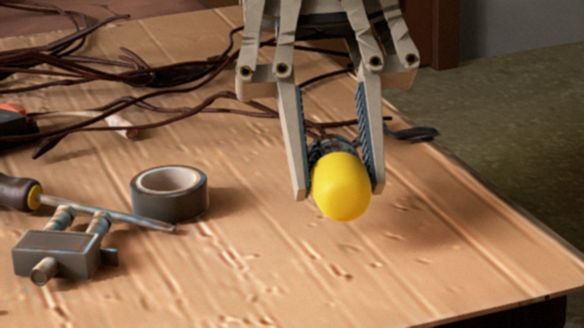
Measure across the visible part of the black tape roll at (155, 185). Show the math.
Physical span ≈ 4.1 cm
Edges: (131, 197), (207, 191)
Span in pixels = sqrt((207 - 131)^2 + (197 - 191)^2) = 76 px
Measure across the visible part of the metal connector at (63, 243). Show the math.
Physical span ≈ 4.5 cm
Edges: (11, 251), (102, 238)
Span in pixels = sqrt((102 - 11)^2 + (251 - 238)^2) = 92 px
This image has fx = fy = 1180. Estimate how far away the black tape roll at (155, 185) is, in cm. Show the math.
Depth = focal length * physical span / span in pixels = 1180 * 4.1 / 76 = 63.7 cm
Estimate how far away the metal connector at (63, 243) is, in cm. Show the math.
Depth = focal length * physical span / span in pixels = 1180 * 4.5 / 92 = 57.7 cm
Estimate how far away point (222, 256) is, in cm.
59.7
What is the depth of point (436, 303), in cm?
54.5
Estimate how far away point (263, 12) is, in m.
0.609
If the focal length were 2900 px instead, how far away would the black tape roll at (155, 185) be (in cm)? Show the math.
Depth = focal length * physical span / span in pixels = 2900 * 4.1 / 76 = 156.4 cm
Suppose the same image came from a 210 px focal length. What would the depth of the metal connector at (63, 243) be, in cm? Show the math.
Depth = focal length * physical span / span in pixels = 210 * 4.5 / 92 = 10.3 cm
